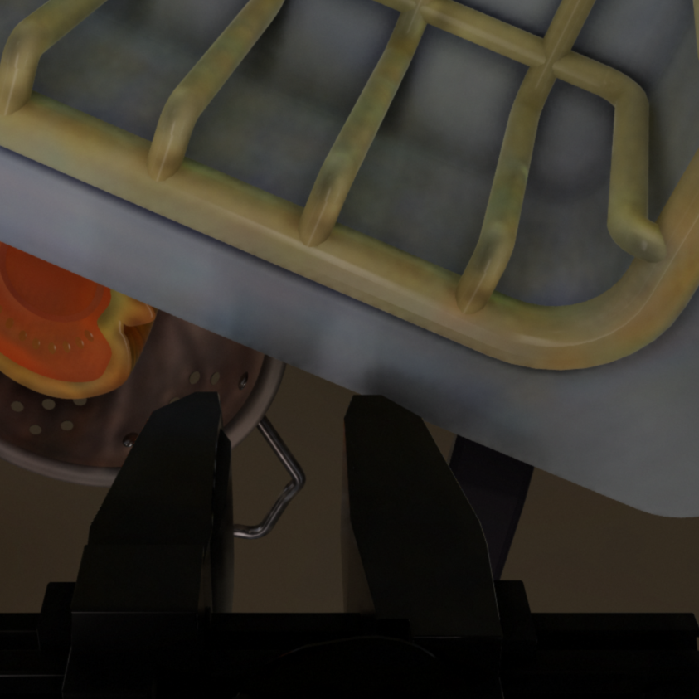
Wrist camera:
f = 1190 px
> Is point <405, 357> leftward or rightward of the gripper?
Right.
> What tool-frame translation puts the tip on point <283, 169>? Answer in cm.
0.1 cm to the left, 3.0 cm up and 4.0 cm forward from the fingertips.
> Along the viewing direction, how far away is point <405, 357>? Answer in cm.
About 18.5 cm.
